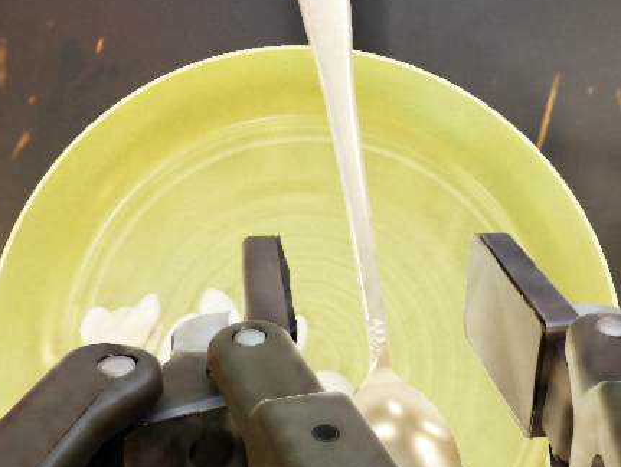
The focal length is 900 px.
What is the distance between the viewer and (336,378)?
0.274m

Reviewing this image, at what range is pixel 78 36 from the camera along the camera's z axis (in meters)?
0.293

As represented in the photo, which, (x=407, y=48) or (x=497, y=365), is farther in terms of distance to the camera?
(x=407, y=48)

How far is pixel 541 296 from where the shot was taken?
0.478 ft

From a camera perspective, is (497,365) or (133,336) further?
(133,336)

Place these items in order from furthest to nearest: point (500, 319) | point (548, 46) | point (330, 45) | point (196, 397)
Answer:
point (548, 46) → point (330, 45) → point (500, 319) → point (196, 397)

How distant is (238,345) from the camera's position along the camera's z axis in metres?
0.122

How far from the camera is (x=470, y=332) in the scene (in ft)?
0.569

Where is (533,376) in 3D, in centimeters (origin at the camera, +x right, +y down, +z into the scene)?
(3.5, 2.2, 14.1)

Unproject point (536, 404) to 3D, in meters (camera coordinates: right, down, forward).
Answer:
(0.036, 0.027, 0.143)

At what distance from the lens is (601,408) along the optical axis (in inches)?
4.19

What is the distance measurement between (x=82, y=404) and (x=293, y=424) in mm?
28

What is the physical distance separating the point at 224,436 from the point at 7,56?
0.687ft

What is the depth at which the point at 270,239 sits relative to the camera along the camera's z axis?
0.163 meters

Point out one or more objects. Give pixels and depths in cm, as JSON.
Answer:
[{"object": "silver spoon", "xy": [383, 411], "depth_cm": 27.1}]

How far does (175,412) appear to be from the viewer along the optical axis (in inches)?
4.63

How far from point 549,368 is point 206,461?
5.5 cm
